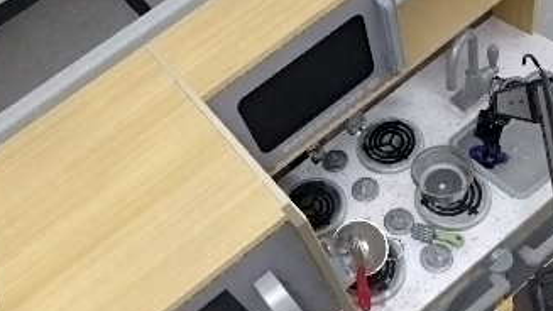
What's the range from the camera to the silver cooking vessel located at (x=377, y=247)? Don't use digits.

nine hundred twenty-nine millimetres

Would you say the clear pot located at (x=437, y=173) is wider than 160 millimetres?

nope

